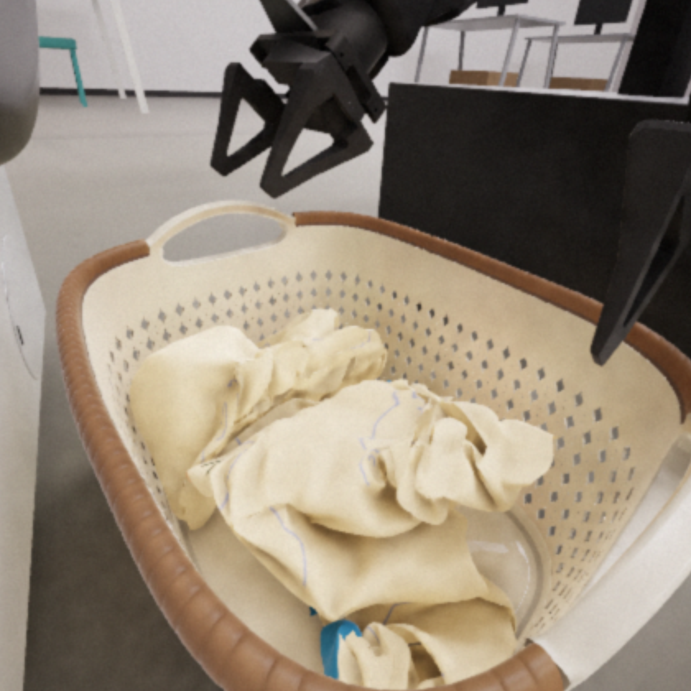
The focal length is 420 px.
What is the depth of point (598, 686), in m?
0.203
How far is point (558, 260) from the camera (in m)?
0.413
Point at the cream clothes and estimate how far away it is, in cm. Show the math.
Pixel: (398, 481)
Endpoints: (299, 597), (539, 429)
Span in pixels = √((539 - 299)² + (597 - 429)²) = 293 px
Physical span ≈ 13.7 cm
Depth = focal length · physical span / span in pixels = 420 · 13.7 / 293 = 19.6 cm
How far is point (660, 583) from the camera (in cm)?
8.9
